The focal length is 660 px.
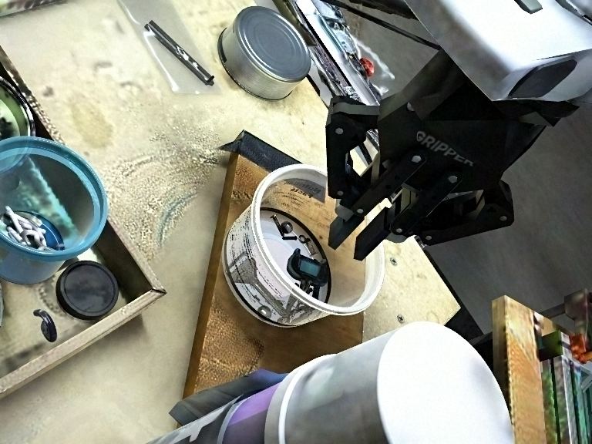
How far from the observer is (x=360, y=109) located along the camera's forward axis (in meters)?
0.377

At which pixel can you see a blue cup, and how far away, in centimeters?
(59,176), 40.7 centimeters

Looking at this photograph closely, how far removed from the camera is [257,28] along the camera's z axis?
0.613 meters

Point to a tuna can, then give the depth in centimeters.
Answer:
[254, 33], 60.8 centimeters

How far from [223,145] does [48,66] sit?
0.477 ft

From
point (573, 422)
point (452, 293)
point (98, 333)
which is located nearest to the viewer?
point (98, 333)

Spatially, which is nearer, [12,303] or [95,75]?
[12,303]

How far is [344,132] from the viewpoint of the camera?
14.63 inches

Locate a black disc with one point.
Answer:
(95, 283)

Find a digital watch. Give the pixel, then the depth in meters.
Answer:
[304,265], 0.519 meters

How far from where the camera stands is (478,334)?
2.138 m

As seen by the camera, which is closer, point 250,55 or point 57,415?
point 57,415

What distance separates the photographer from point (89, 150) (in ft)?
1.600

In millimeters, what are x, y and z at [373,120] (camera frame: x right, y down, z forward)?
(44, -57, 375)

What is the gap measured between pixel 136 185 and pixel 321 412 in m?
0.318

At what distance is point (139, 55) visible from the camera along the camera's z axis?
1.830 ft

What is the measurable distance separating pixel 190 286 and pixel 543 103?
0.922 ft

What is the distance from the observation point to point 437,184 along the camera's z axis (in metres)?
0.384

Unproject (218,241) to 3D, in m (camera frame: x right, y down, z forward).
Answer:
(-0.059, 0.015, 0.506)

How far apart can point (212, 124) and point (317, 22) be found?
1.150 feet

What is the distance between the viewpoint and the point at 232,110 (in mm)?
594
